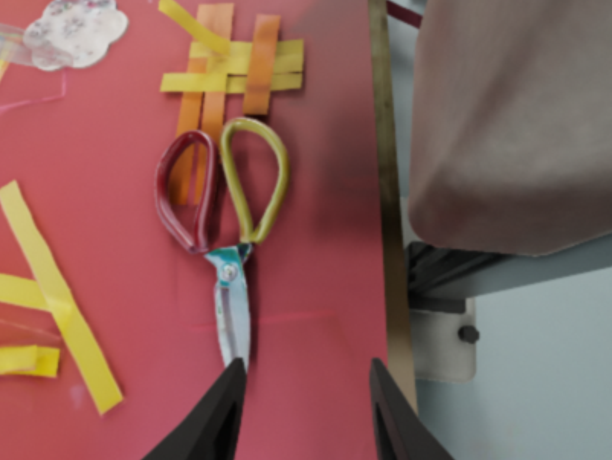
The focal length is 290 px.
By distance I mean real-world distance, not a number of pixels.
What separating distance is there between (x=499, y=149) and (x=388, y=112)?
188 mm

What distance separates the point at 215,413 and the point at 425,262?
0.512 meters

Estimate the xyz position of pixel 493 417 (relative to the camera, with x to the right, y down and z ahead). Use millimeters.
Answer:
(537, 537, 763)

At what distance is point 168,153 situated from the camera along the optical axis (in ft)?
0.802

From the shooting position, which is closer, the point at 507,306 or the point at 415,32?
the point at 507,306

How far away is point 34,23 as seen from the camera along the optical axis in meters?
0.327

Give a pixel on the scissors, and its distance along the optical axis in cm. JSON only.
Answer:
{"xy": [229, 291], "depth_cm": 20.8}

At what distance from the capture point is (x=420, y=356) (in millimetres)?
663

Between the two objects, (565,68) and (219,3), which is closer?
(565,68)

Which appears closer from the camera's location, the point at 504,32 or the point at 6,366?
the point at 504,32

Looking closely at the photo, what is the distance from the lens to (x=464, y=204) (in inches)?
4.66

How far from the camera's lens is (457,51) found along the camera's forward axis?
0.116m

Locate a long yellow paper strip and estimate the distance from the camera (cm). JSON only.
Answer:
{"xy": [28, 242], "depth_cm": 25.1}

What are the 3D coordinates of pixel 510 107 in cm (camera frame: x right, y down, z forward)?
(5.5, -3.2, 7.8)

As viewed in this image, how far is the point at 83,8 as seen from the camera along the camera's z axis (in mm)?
330

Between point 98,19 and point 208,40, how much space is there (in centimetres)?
13.1

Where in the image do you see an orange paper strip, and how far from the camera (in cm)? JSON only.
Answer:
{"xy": [258, 77], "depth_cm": 27.7}

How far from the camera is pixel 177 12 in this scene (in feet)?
0.863

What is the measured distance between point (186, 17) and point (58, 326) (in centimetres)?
26.8

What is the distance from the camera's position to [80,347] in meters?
0.218
